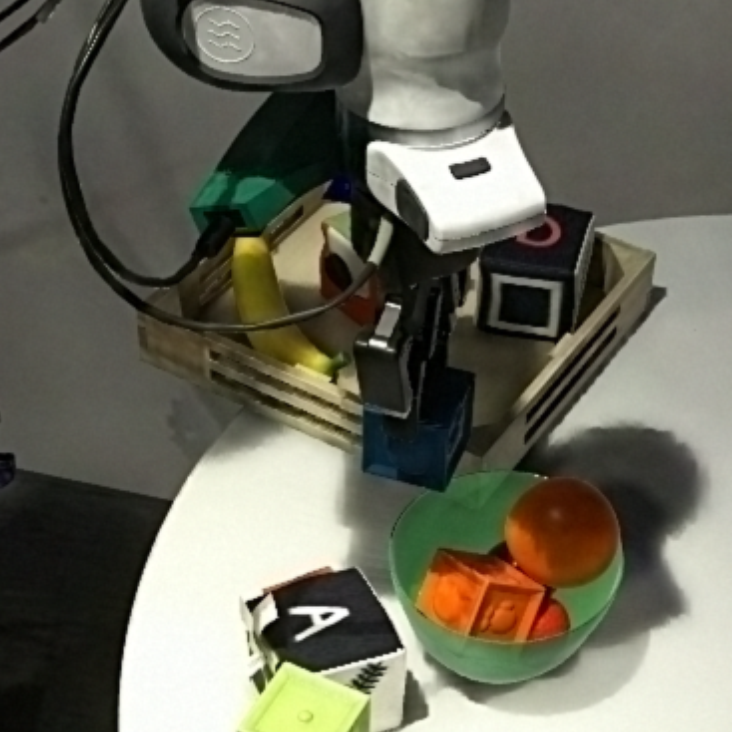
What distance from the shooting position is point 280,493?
4.414ft

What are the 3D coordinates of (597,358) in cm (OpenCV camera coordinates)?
(18.0, -0.6, 144.4)

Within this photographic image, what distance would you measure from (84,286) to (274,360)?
2.758ft

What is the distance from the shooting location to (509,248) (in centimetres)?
142.8

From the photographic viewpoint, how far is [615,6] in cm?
174.0

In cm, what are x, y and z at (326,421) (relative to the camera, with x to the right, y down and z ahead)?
(-2.9, 4.1, 138.3)

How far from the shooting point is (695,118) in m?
1.791

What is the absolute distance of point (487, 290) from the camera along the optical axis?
4.719 feet

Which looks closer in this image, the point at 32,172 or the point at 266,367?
the point at 266,367

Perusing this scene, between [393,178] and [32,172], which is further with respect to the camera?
[32,172]

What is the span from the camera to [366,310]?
4.780ft

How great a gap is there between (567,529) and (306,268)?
1.476ft

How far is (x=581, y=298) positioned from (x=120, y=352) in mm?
850

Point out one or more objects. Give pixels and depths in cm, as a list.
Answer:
- toy orange (551, 543): 116.4 cm

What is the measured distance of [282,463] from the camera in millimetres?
1369

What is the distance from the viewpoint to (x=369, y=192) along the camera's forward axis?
974 mm

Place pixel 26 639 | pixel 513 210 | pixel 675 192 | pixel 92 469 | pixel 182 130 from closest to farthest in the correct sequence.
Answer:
1. pixel 513 210
2. pixel 675 192
3. pixel 182 130
4. pixel 26 639
5. pixel 92 469

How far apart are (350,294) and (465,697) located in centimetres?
37.2
